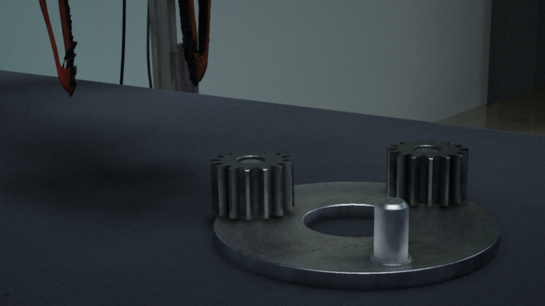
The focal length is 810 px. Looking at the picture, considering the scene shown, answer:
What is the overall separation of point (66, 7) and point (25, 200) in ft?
0.395

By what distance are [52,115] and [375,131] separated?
11.39 inches

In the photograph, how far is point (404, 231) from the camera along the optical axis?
0.335m

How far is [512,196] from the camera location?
0.455 m

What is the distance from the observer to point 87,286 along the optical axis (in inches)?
13.42

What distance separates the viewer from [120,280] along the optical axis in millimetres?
346

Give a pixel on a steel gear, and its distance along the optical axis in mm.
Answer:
(417, 180), 409 mm

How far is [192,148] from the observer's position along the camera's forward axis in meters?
0.584

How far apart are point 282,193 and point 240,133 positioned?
24.1cm

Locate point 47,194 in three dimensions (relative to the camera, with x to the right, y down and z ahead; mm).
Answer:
(-132, 24, 476)

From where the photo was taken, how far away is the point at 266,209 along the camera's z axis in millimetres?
392

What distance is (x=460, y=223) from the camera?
386 millimetres

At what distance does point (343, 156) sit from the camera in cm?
55.2

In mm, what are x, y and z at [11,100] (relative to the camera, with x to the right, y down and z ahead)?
(-258, -52, 798)

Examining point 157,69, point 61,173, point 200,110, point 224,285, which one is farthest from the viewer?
point 157,69

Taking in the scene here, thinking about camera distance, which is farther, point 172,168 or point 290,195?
point 172,168

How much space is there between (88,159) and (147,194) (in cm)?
10.2
